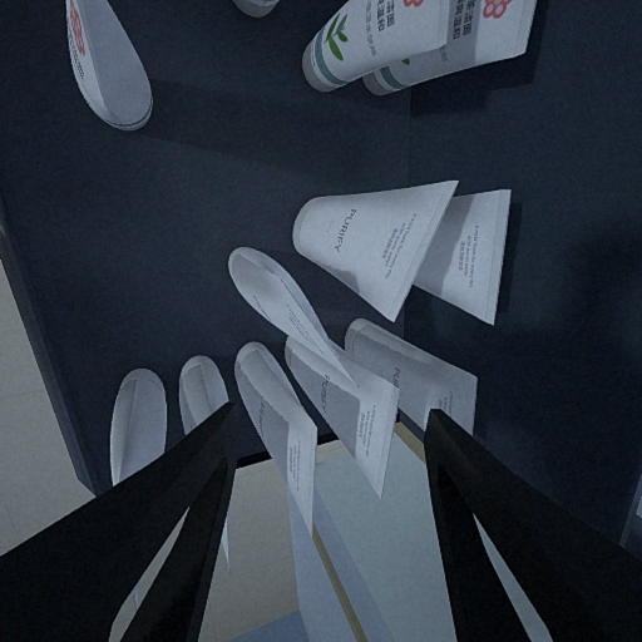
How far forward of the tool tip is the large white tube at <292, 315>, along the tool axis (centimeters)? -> About 9.2 cm.
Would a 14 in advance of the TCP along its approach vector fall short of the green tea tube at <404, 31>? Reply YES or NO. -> NO.
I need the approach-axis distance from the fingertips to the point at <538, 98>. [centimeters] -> About 18.9 cm.
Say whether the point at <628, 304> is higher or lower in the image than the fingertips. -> Higher.
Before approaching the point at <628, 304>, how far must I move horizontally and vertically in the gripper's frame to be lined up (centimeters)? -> Right by 15.9 cm and down by 1.3 cm.
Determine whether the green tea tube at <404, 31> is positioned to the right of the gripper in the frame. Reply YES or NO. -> YES.
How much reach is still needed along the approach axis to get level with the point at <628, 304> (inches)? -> About 4.1 in.
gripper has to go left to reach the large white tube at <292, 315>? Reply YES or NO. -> YES.
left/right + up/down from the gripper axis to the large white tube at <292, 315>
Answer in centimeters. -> Left by 2.2 cm and down by 1.6 cm.
